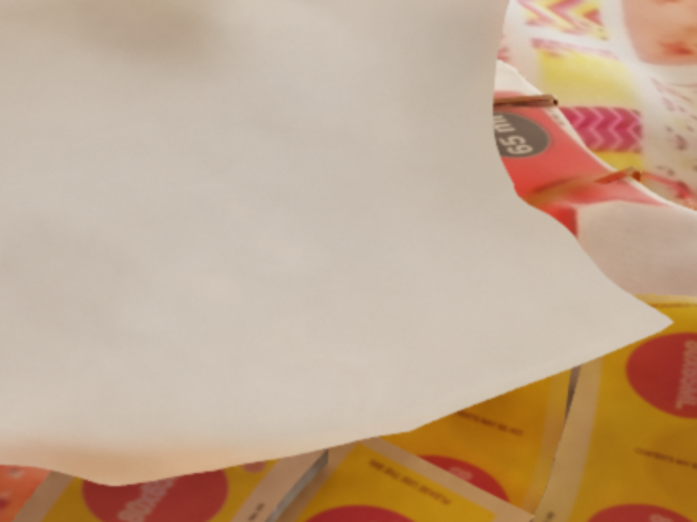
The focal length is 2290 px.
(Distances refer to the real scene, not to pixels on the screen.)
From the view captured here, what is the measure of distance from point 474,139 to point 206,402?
0.130 m

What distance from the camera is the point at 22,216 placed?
1.866 ft

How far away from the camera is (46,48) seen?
0.629 meters

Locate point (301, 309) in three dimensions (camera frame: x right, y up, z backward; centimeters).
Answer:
(-1.1, -1.1, -53.4)

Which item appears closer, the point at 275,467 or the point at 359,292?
the point at 359,292

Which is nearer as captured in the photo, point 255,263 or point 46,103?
point 255,263

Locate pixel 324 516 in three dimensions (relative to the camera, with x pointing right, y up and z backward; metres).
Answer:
(-0.006, -0.064, -0.575)

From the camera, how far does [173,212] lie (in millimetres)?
576

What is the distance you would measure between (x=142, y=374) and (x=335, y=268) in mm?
64

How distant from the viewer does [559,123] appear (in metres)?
0.881

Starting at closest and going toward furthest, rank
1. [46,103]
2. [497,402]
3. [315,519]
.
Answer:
[315,519] → [46,103] → [497,402]

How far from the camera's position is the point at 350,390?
505mm

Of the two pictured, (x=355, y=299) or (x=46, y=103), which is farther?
(x=46, y=103)

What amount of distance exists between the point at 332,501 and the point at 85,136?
11.7 cm

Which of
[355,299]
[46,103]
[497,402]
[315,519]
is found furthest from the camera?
[497,402]

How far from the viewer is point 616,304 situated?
519mm

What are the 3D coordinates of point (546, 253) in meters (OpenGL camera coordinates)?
(0.047, 0.002, -0.544)

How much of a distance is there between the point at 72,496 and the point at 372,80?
0.141 metres

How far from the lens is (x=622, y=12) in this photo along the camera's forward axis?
105.2 centimetres

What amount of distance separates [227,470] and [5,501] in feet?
0.554

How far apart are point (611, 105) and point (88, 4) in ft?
1.217

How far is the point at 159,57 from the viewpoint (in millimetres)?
630

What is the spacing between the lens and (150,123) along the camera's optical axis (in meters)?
0.609
